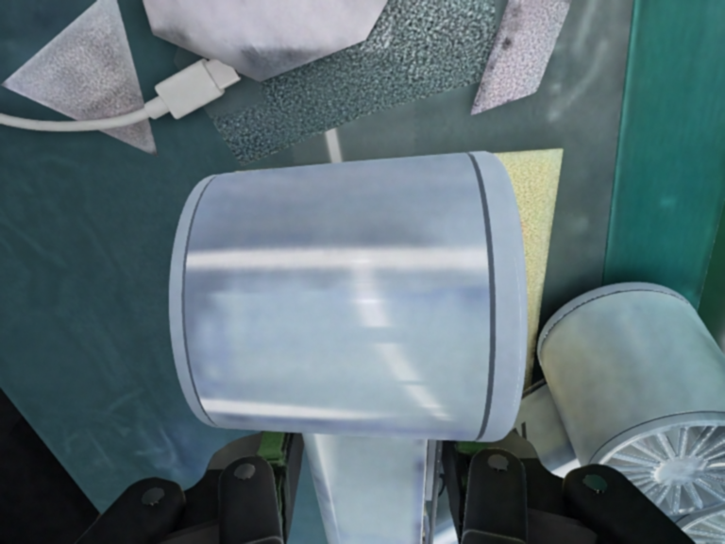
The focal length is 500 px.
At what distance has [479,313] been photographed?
0.077 meters

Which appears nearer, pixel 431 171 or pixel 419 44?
pixel 431 171

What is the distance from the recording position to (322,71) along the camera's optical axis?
0.147 metres

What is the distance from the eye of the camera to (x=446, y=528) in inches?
8.20

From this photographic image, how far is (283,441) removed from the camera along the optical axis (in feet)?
0.397

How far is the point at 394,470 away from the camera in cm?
12.8

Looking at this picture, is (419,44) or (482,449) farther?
(419,44)

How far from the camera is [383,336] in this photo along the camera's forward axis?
79 millimetres

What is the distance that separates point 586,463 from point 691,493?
36 mm

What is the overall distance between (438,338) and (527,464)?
0.184 feet

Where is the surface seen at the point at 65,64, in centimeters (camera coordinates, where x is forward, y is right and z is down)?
(14.5, -8.6, -6.0)

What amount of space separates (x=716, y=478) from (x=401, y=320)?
141mm

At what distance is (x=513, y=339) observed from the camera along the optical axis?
0.077 m

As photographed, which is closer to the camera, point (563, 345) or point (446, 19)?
point (446, 19)

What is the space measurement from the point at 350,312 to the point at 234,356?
0.070ft

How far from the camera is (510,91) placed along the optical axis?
149 millimetres

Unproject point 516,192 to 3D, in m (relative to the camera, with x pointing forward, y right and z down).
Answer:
(0.168, 0.052, -0.027)
